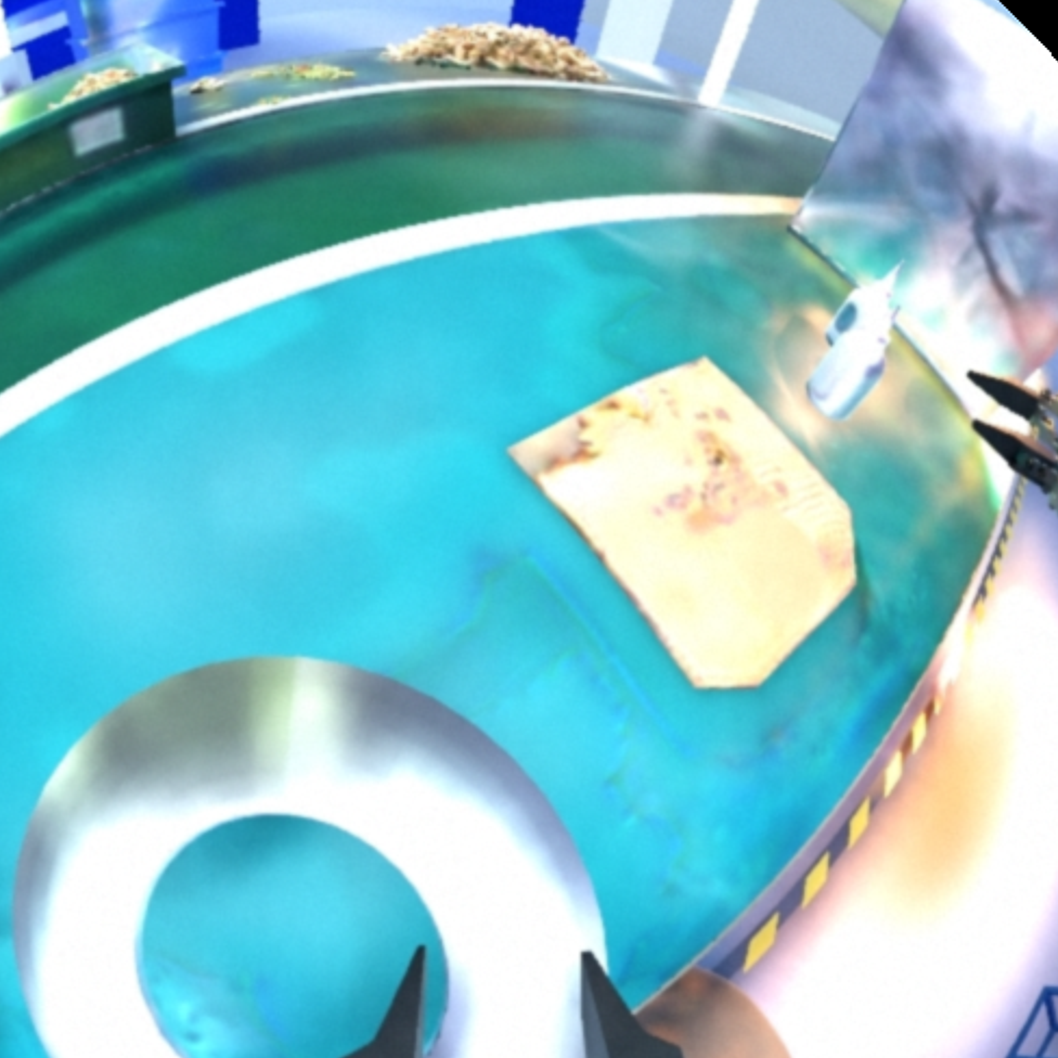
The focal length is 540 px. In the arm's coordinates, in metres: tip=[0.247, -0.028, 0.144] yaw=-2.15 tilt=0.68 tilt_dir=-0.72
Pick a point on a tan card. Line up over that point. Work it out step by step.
Tan card: at (684, 491)
Spot straight below the gripper: (461, 894)
Gap right in the picture: about 0.109 m
Gap up in the picture: about 0.175 m
Picture right, in the arm's axes = (cos(yaw), sin(yaw)) = (cos(-2.15), sin(-2.15)) = (-0.547, -0.837)
Picture up, in the arm's axes = (-sin(yaw), cos(yaw)) = (0.837, -0.547)
Move = gap right * picture right + gap up * picture up = 0.109 * (-0.547, -0.837) + 0.175 * (0.837, -0.547) = (0.087, -0.187) m
Goal = tip + move = (0.247, -0.028) + (0.087, -0.187) = (0.334, -0.215) m
Length of the move = sqrt(0.087^2 + (-0.187)^2) = 0.206 m
Lined up before the move (within 0.02 m)? 0.206 >= 0.02, so no
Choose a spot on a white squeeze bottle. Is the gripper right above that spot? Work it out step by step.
White squeeze bottle: at (853, 363)
Spot straight below the gripper: (461, 894)
Gap right in the picture: about 0.242 m
Gap up in the picture: about 0.264 m
Picture right, in the arm's axes = (cos(yaw), sin(yaw)) = (cos(-2.15), sin(-2.15)) = (-0.547, -0.837)
Picture up, in the arm's axes = (-sin(yaw), cos(yaw)) = (0.837, -0.547)
Move = gap right * picture right + gap up * picture up = 0.242 * (-0.547, -0.837) + 0.264 * (0.837, -0.547) = (0.089, -0.347) m
Goal = tip + move = (0.247, -0.028) + (0.089, -0.347) = (0.336, -0.375) m
Length of the move = sqrt(0.089^2 + (-0.347)^2) = 0.358 m
Lined up (within 0.02 m)? 0.358 >= 0.02, so no
